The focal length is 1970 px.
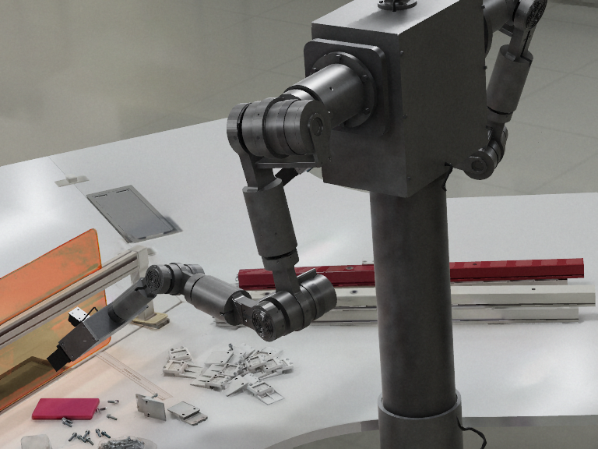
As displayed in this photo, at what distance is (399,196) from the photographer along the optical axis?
131.72 inches

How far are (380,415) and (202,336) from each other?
108.3 cm

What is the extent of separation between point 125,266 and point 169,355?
246 mm

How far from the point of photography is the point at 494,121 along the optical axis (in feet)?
12.405

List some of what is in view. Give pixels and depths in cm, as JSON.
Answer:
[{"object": "clear ruler", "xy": [152, 386], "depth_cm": 444.9}, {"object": "grooved rail", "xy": [561, 312], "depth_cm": 458.2}, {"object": "off-white rail", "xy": [546, 298], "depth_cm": 457.9}, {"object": "bracket", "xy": [191, 411], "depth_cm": 429.7}, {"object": "red rail", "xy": [505, 267], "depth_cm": 473.2}]

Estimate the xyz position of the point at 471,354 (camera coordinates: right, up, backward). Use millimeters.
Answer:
(393, -295, -4484)

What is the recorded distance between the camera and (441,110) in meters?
3.385

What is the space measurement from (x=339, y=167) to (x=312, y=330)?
1306 millimetres

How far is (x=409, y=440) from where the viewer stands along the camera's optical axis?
3.623 meters

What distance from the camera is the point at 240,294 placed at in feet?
10.740

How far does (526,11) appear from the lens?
11.922 feet

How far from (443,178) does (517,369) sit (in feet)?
3.406

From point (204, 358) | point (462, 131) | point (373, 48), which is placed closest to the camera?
point (373, 48)

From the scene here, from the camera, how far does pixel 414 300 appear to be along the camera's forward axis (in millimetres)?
3519

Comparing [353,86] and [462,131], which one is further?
[462,131]

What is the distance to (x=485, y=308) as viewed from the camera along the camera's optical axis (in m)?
4.607

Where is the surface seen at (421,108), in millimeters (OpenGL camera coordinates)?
(207, 195, -3326)
